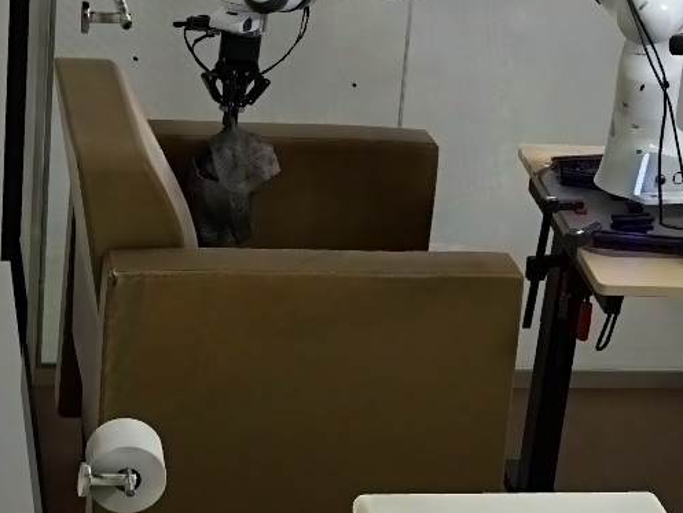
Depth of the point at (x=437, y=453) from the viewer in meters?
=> 4.20 meters
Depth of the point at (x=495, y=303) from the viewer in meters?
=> 4.12 meters
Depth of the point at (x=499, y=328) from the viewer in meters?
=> 4.14 meters
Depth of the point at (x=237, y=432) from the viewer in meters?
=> 4.12 meters
